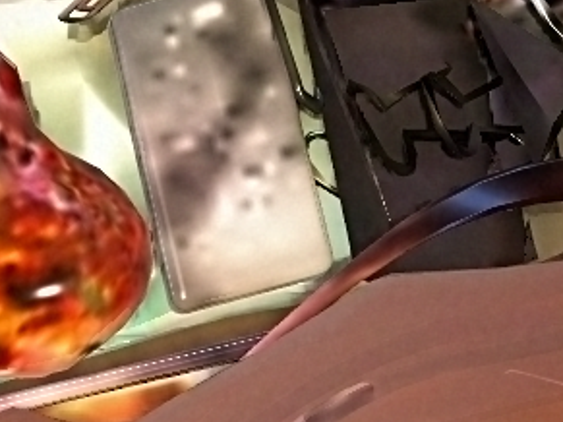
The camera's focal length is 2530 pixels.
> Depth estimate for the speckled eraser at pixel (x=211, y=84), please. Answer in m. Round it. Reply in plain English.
I'd say 0.36 meters.
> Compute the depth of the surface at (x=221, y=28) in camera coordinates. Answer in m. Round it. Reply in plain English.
Roughly 0.36 meters from the viewpoint.
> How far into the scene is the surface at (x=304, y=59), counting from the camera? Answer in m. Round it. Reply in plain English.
It's about 0.37 meters away.
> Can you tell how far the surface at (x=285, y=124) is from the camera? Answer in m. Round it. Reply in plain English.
0.36 meters, roughly.
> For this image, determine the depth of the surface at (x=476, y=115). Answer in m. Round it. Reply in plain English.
Depth: 0.37 meters.
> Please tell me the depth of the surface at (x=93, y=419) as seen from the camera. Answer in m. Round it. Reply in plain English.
Roughly 0.36 meters from the viewpoint.
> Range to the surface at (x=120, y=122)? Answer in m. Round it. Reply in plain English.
Depth: 0.37 meters.
